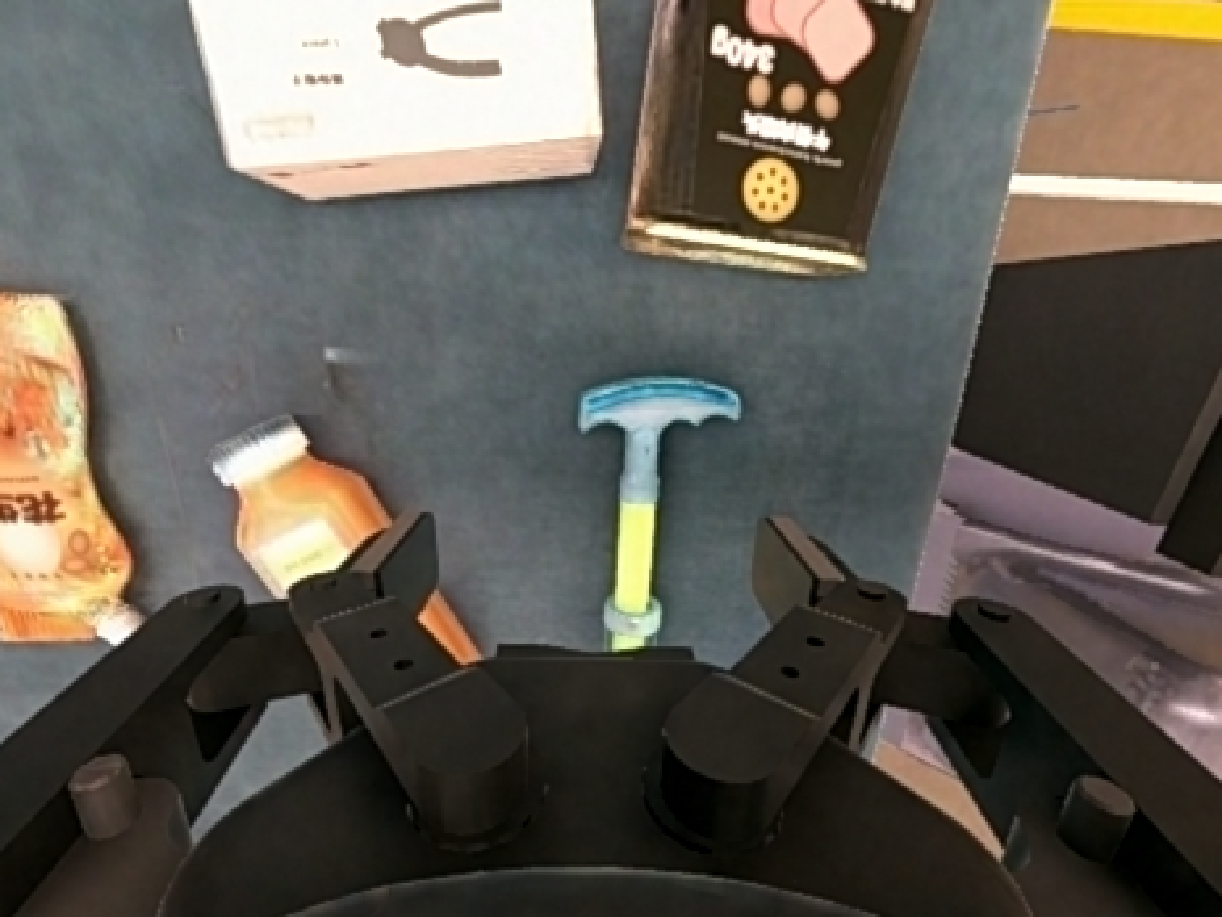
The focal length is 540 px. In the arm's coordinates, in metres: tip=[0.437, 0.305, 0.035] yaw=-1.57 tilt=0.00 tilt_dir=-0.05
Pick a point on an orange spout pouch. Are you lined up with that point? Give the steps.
Orange spout pouch: pixel (19, 366)
Going straight down, the gripper lands at: (595, 435)
Gap right in the image ≈ -0.265 m
Gap up in the image ≈ 0.032 m
Image right, in the arm's axes = (cos(yaw), sin(yaw)) = (cos(-1.57), sin(-1.57)) = (0.001, -1.000)
Image up, in the arm's axes = (-sin(yaw), cos(yaw)) = (1.000, 0.001)
Move = gap right · image right + gap up · image up = -0.265 · (0.001, -1.000) + 0.032 · (1.000, 0.001) = (0.032, 0.265) m
New position = tip + move = (0.437, 0.305) + (0.032, 0.265) = (0.469, 0.570) m
Length of the move = √(0.032² + 0.265²) = 0.267 m
Lined up (within 0.02 m)? 0.267 ≥ 0.02, so no
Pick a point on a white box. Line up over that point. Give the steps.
White box: pixel (437, 67)
Going straight down, the gripper lands at: (595, 435)
Gap right in the image ≈ -0.054 m
Gap up in the image ≈ 0.135 m
Image right, in the arm's axes = (cos(yaw), sin(yaw)) = (cos(-1.57), sin(-1.57)) = (0.001, -1.000)
Image up, in the arm's axes = (-sin(yaw), cos(yaw)) = (1.000, 0.001)
Move = gap right · image right + gap up · image up = -0.054 · (0.001, -1.000) + 0.135 · (1.000, 0.001) = (0.135, 0.054) m
New position = tip + move = (0.437, 0.305) + (0.135, 0.054) = (0.572, 0.359) m
Length of the move = √(0.135² + 0.054²) = 0.145 m
Lined up to begin with (within 0.02 m)? 0.145 ≥ 0.02, so no
